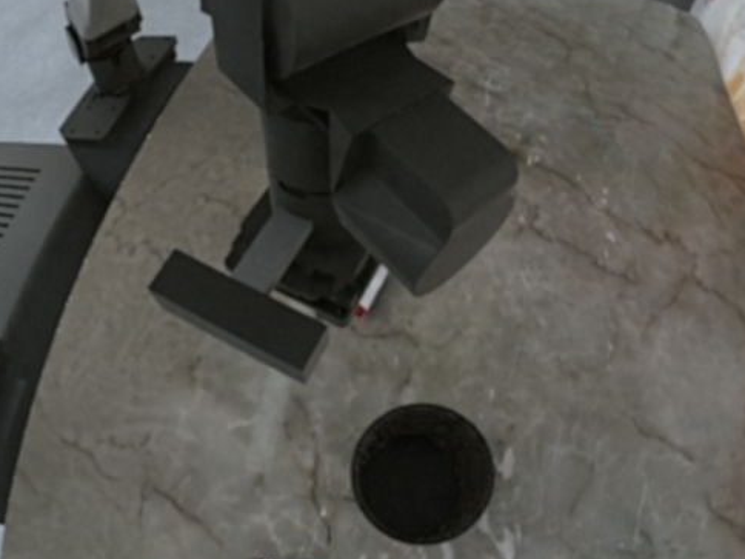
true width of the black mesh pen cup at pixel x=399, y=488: 8.9 cm
